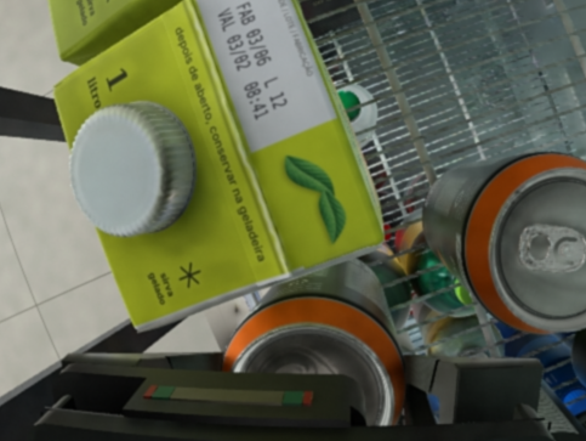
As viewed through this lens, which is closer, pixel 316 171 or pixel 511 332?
pixel 316 171

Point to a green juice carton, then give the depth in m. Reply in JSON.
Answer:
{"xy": [261, 99], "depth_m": 0.117}

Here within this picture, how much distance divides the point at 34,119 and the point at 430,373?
24.48 inches

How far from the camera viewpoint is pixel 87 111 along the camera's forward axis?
0.134 metres

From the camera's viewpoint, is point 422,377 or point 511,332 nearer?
point 422,377

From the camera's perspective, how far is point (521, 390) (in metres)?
0.107

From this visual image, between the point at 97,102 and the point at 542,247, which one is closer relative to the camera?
the point at 97,102

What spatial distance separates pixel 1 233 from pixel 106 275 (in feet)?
1.391

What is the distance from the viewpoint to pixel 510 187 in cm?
16.1

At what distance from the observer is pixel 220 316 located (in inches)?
59.74

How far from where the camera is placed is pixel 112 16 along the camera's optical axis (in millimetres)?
128

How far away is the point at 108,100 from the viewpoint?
0.431ft

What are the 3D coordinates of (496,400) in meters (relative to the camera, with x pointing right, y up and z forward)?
(0.045, -0.040, 0.108)

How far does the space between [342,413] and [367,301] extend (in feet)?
0.321

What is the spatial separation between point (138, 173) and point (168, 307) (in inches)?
1.45

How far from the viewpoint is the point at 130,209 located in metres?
0.120

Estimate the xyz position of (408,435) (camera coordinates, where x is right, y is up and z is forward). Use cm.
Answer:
(2.0, -3.7, 8.6)

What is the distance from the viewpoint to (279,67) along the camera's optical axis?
115 mm
